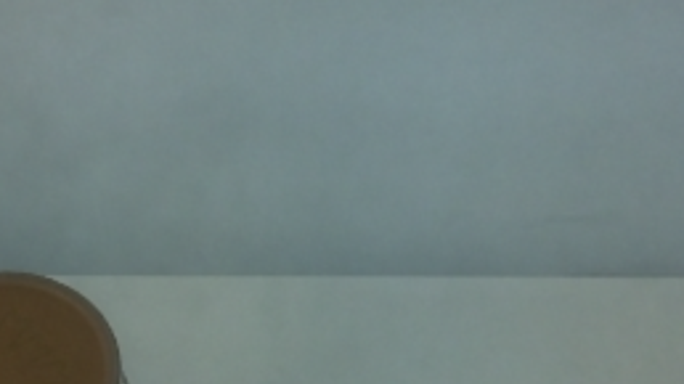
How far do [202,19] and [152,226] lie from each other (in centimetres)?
9.0

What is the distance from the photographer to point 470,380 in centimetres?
49.5

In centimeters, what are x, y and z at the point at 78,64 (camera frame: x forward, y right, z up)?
(43.7, -7.3, 3.5)

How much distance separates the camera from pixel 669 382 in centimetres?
50.1

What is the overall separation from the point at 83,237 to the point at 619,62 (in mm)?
171

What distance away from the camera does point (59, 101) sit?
44.8 centimetres

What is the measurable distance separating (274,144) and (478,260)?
0.289 feet

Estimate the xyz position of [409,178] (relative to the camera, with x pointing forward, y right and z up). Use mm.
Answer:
(483, 20, 4)

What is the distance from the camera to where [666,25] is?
1.442 ft

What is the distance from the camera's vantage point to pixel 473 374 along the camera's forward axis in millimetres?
497

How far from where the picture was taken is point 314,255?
20.05 inches

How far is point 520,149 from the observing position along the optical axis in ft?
1.559

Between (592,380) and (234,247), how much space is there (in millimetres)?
119

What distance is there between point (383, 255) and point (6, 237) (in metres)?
0.120

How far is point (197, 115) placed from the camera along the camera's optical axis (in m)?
0.455

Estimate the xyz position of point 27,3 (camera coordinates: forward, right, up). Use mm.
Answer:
(418, -83, 50)

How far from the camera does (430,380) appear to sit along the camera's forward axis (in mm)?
494
